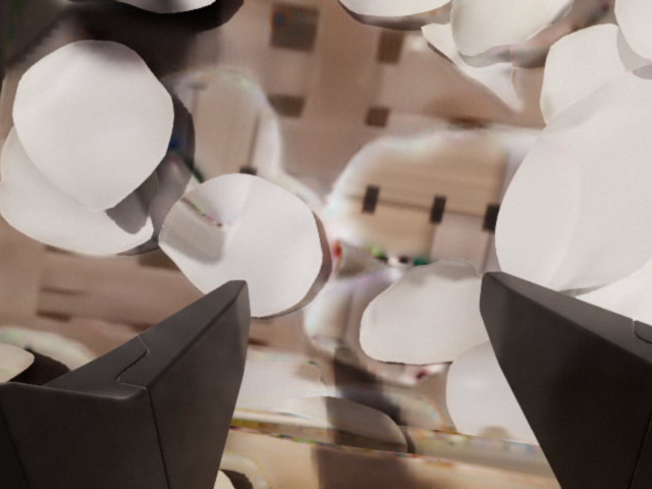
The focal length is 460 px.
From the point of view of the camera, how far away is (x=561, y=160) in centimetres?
13.6

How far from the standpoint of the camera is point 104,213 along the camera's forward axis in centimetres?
14.0

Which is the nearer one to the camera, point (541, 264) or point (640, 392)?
point (640, 392)

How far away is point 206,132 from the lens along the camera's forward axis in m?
0.141

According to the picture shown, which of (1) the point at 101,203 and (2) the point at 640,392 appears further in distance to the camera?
(1) the point at 101,203

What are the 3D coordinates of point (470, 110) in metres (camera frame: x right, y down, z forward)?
(0.043, -0.041, 0.141)

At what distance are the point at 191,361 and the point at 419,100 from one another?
10.6cm

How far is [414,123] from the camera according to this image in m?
0.142

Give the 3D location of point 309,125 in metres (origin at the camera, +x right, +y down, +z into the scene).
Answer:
(-0.005, -0.036, 0.142)

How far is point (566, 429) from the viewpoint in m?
0.079

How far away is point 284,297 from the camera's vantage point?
0.472 feet

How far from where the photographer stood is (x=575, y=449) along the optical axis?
0.253 feet

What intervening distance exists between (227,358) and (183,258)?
2.44 inches

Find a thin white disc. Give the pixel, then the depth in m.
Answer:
(101,116), 0.129 m

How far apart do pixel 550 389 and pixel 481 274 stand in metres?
0.067

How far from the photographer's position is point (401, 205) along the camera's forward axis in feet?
0.474

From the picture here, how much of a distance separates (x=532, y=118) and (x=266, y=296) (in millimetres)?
97
